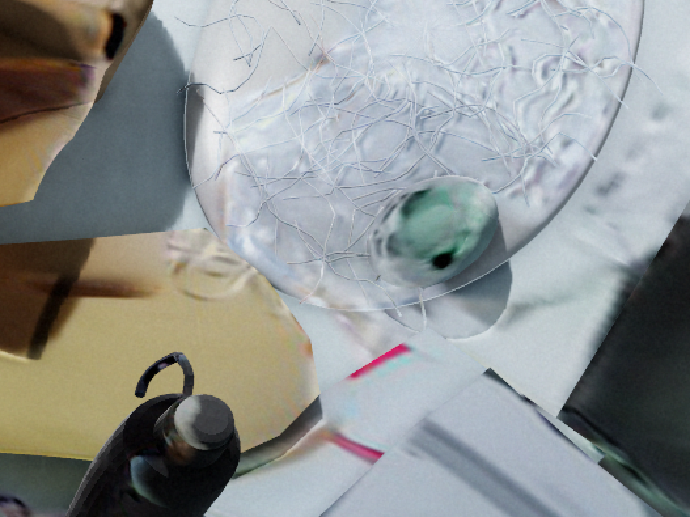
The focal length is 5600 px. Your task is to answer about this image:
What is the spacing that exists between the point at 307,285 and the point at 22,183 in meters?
0.29

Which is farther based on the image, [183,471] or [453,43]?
[453,43]

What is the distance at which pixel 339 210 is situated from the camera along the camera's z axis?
4.40 m

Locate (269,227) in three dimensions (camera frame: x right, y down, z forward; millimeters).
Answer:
(-59, -25, 4378)

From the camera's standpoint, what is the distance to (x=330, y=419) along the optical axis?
4.32 metres

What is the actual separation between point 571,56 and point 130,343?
1.633 feet

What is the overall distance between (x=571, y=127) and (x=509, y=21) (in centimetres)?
10.0

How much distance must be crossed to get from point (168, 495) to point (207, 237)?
1.113 ft

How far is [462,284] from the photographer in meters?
4.43

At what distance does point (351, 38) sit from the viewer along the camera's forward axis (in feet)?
14.68

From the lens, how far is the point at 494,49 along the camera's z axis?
451.2cm

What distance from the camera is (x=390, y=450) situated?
429.6cm

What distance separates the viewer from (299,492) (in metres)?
4.28

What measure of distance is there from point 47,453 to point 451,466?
330 millimetres

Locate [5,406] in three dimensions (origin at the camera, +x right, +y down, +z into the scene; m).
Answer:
(-0.253, 0.111, 4.184)

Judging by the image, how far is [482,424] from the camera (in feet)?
14.21

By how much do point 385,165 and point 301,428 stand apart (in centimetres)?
24.5

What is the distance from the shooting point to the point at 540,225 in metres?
4.48

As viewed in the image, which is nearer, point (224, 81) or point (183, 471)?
point (183, 471)

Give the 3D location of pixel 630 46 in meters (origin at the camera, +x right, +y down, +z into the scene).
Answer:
(0.234, -0.174, 4.579)
